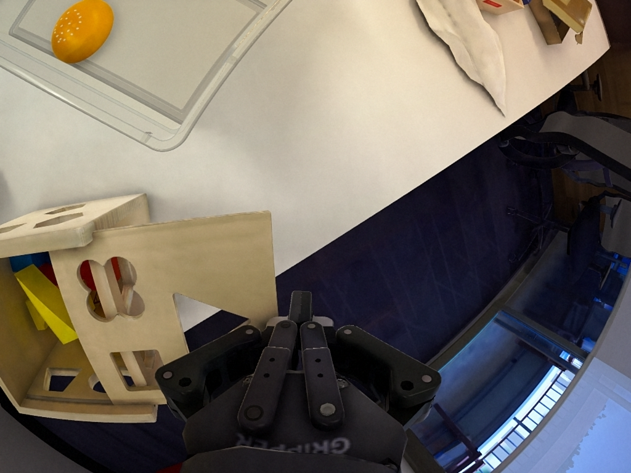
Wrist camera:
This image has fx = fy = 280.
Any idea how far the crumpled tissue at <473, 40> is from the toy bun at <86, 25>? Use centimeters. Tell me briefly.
~47 centimetres
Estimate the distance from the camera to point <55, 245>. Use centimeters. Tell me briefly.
I'd say 10 centimetres.
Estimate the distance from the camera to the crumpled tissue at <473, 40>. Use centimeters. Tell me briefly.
Maybe 28 centimetres.
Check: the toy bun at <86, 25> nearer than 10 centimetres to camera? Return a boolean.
false
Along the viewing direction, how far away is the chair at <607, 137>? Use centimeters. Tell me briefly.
The camera is 55 centimetres from the chair at <607, 137>.
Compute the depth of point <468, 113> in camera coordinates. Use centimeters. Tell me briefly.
About 33 centimetres from the camera.
